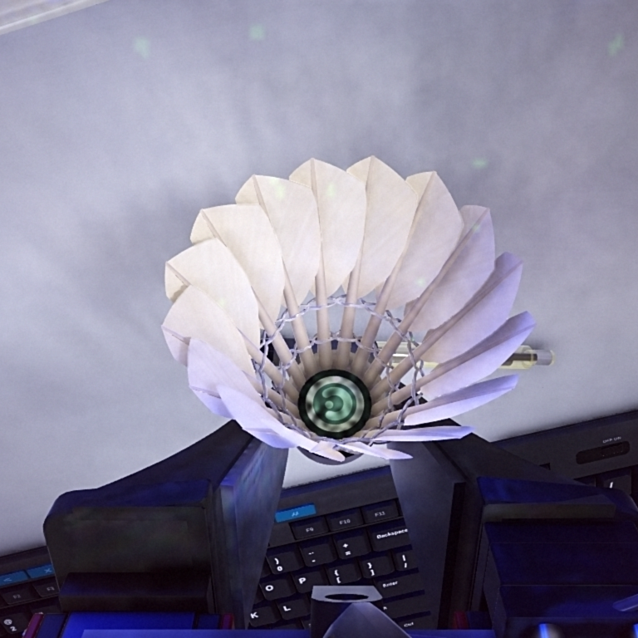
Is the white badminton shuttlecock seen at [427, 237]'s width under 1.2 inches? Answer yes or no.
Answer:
no
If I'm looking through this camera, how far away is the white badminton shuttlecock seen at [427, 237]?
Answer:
I'd estimate 5 inches.
